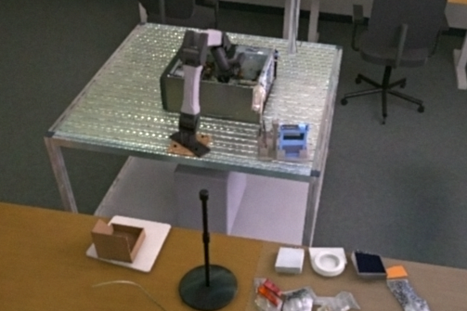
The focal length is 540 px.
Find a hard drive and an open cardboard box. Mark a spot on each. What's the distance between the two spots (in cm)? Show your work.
Hard drive: at (291, 137), depth: about 222.4 cm
Open cardboard box: at (119, 246), depth: about 187.1 cm
Difference in the image plane: about 74.4 cm
Depth difference = 222.4 - 187.1 = 35.3 cm
Total distance = sqrt(difference in the image plane^2 + depth difference^2) = sqrt(74.4^2 + 35.3^2) = 82.3 cm
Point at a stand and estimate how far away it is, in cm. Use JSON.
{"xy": [219, 286], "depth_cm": 184.8}
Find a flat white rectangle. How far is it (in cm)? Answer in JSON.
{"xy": [145, 259], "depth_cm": 193.8}
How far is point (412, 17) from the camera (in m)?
3.508
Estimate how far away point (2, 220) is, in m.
2.065
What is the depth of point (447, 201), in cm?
340.9
